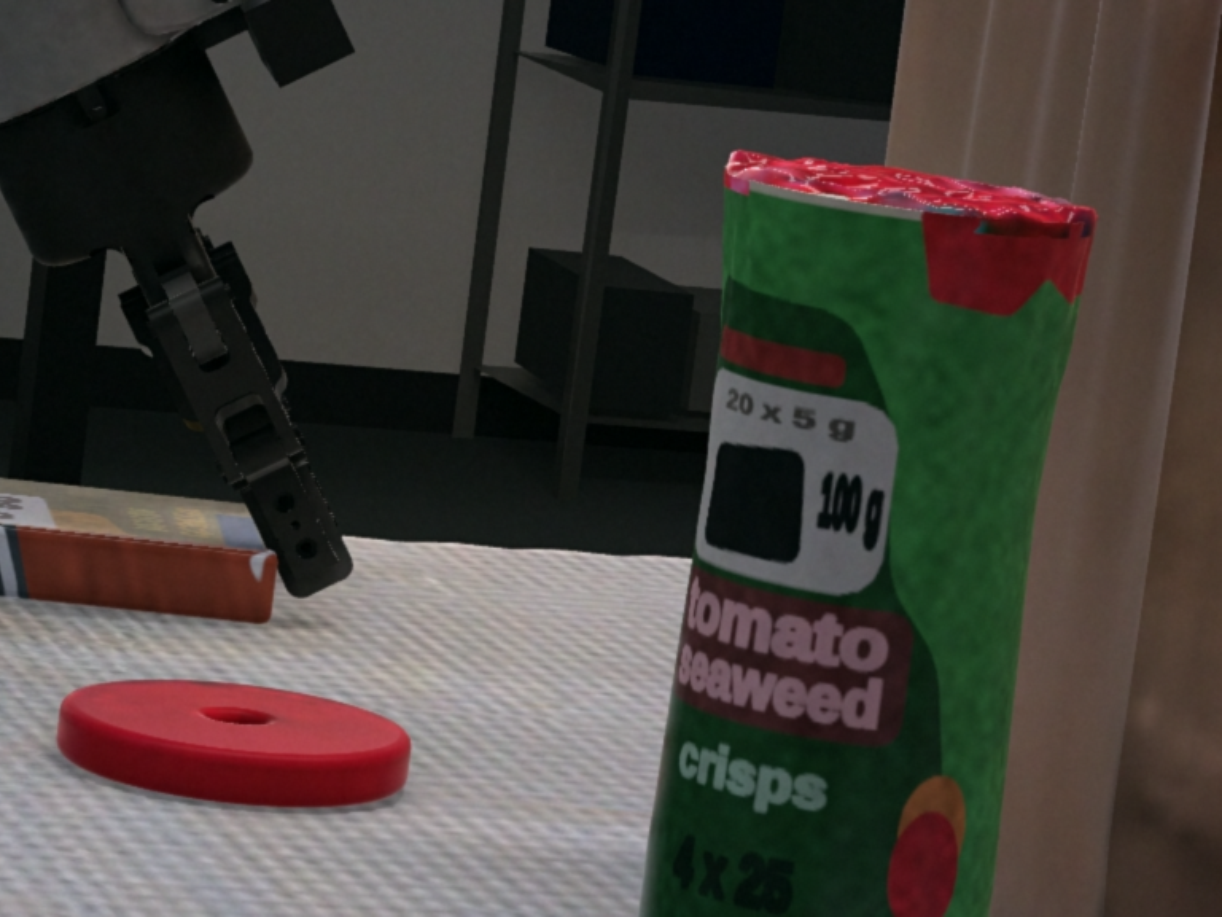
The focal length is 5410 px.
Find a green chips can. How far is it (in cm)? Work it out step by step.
Pixel: (895, 465)
Opposite edges: (695, 533), (1027, 572)
Span in the image = √((1027 - 695)² + (572 - 533)²) = 334 px
Physical span ≈ 6.3 cm
Depth = focal length · physical span / span in the image = 5410 · 6.3 / 334 = 102.0 cm
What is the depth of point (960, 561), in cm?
100.9
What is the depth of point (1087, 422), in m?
1.167
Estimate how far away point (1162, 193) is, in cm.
113.8
